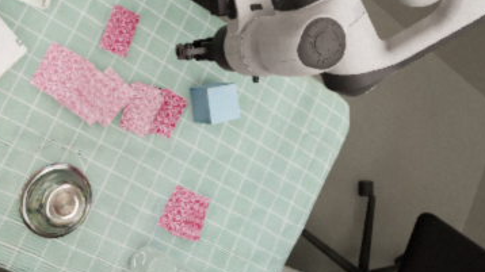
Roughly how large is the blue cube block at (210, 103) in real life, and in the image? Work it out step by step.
Actual size ≈ 9.6 cm
Opposite edges: (191, 106), (238, 100)
Size in pixels = sqrt((238 - 191)^2 + (106 - 100)^2) = 47 px
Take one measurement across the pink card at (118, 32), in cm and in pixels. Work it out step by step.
Actual size ≈ 8.8 cm
Opposite edges: (111, 52), (128, 9)
Size in pixels = sqrt((128 - 111)^2 + (52 - 9)^2) = 46 px
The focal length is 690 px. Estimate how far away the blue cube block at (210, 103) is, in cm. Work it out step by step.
Depth = focal length * actual size / size in pixels = 690 * 9.6 / 47 = 140.9 cm
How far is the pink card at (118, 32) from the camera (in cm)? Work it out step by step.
Depth = focal length * actual size / size in pixels = 690 * 8.8 / 46 = 132.0 cm
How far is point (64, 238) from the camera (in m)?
1.237
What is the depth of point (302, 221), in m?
1.516
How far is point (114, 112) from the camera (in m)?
1.279
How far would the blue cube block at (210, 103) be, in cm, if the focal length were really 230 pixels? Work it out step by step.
Depth = focal length * actual size / size in pixels = 230 * 9.6 / 47 = 47.0 cm
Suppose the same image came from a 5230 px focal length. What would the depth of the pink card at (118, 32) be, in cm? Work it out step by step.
Depth = focal length * actual size / size in pixels = 5230 * 8.8 / 46 = 1000.5 cm
